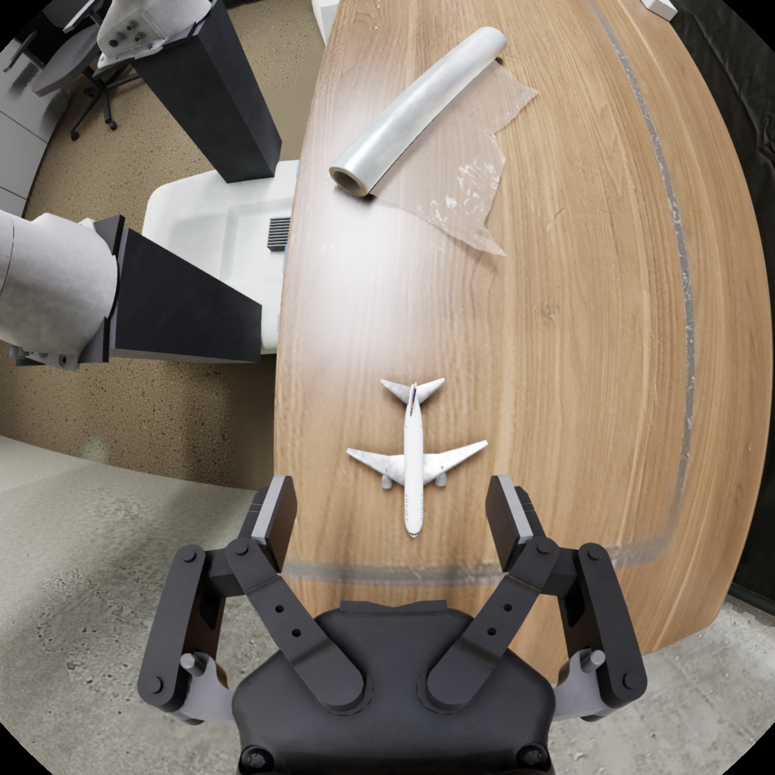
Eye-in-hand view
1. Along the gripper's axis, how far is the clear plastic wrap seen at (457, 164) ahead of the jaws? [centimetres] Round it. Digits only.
26
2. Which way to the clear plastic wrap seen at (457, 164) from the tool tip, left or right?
right
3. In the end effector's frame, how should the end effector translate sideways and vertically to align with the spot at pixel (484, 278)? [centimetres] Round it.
9 to the right, 6 up
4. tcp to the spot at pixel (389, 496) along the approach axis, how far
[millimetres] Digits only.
123
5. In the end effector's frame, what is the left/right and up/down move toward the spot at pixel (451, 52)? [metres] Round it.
0.07 to the right, 0.33 up
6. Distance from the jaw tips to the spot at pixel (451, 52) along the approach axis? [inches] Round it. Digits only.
11
